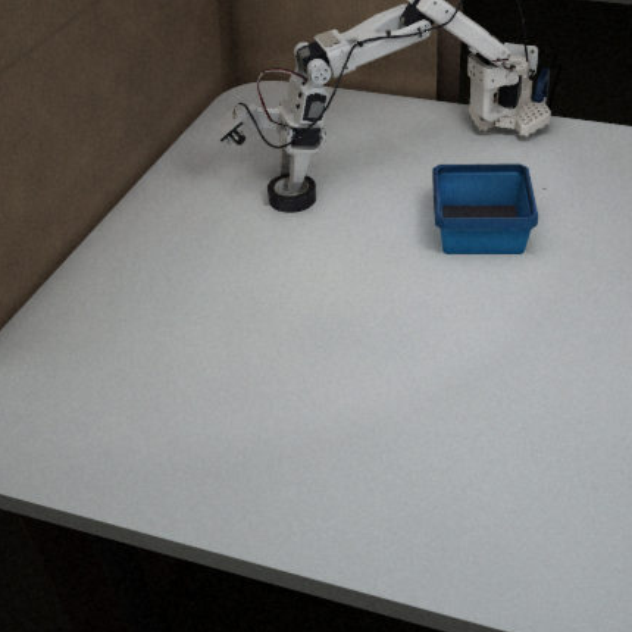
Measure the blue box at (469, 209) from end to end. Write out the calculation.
True span ≈ 11.3 cm
Edge pixels: (433, 210), (536, 208)
Span in pixels = √((536 - 433)² + (210 - 208)²) = 103 px
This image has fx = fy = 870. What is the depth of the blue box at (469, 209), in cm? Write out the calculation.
Depth = focal length · true span / span in pixels = 870 · 11.3 / 103 = 95.4 cm
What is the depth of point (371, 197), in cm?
107.6
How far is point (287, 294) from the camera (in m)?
0.938
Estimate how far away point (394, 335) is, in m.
0.886
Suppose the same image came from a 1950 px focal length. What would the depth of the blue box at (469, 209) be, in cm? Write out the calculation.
Depth = focal length · true span / span in pixels = 1950 · 11.3 / 103 = 213.9 cm
